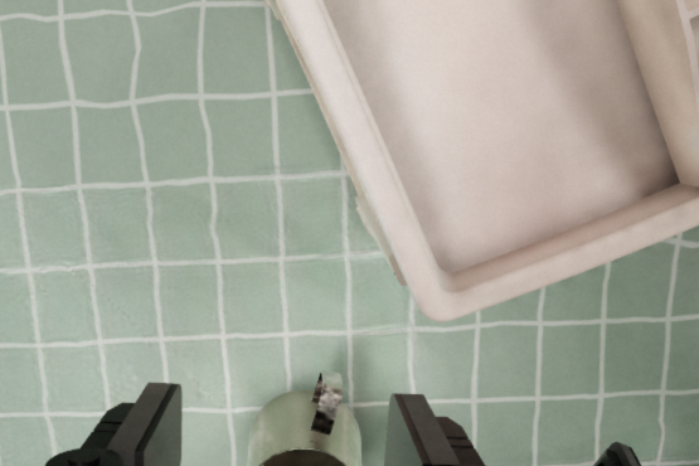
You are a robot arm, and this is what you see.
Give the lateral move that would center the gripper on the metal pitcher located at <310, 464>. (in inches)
Right: 0.5 inches.
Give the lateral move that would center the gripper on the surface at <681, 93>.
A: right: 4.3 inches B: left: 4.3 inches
A
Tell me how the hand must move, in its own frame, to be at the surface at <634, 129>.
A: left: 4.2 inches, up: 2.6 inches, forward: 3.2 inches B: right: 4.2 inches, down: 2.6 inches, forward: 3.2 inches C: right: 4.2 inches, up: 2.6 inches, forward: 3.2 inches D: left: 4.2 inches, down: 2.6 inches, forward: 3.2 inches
C
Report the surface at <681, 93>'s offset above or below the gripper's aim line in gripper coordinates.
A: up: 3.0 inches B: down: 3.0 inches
A
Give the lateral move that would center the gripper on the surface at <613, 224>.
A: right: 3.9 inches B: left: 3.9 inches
A
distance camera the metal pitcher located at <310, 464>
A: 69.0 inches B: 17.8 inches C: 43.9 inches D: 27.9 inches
B
